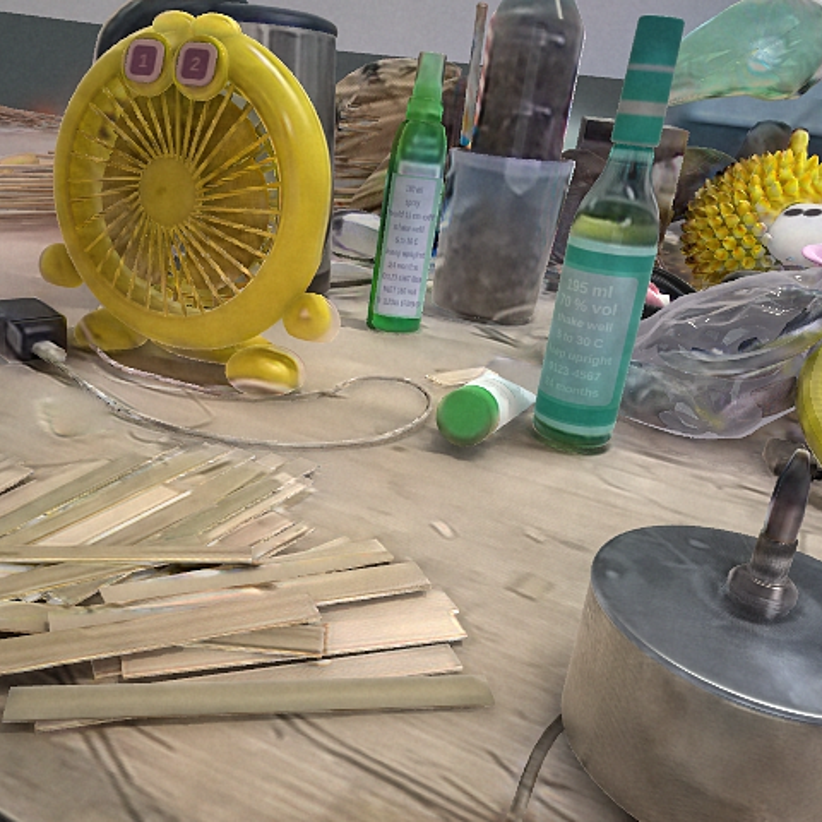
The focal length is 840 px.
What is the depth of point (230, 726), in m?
0.27
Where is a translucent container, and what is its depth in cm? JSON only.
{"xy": [506, 228], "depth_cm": 70.7}
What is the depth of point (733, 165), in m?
0.94
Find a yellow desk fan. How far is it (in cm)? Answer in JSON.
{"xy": [160, 142], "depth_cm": 53.5}
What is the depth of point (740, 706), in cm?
22.2
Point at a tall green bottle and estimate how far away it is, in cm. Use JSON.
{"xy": [625, 238], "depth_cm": 45.8}
